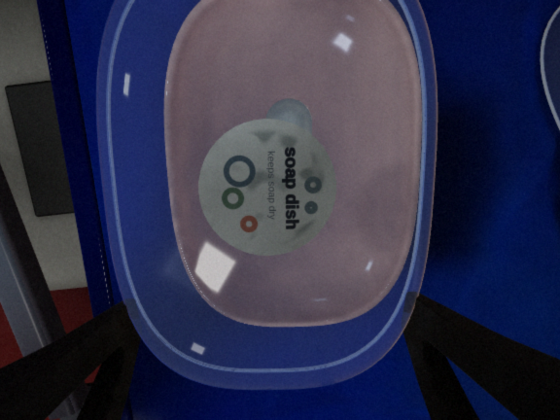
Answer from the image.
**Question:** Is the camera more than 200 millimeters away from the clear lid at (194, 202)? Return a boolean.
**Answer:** False

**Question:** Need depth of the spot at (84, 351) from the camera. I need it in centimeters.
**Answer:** 7.9 centimeters.

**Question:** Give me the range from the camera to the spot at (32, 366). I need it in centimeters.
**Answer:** 6.7 centimeters.

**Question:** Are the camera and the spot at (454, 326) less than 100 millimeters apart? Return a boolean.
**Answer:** True

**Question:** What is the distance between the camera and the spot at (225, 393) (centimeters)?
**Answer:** 18.7 centimeters.

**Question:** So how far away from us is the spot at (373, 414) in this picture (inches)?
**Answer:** 7.6 inches.

